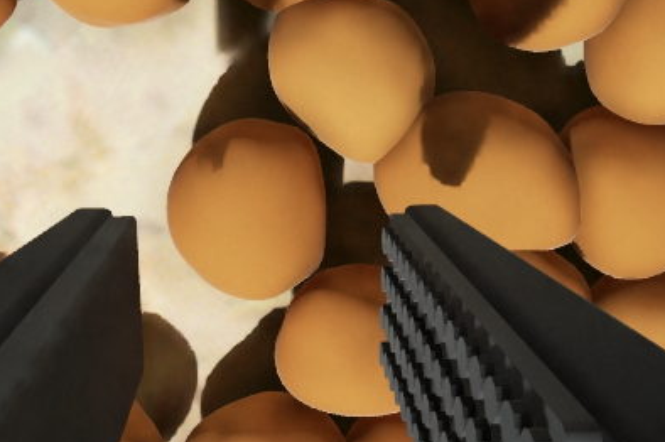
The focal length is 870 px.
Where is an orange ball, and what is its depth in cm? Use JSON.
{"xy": [216, 223], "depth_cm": 13.4}
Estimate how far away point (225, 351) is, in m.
0.17
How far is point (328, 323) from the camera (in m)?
0.14
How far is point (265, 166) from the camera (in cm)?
13.4
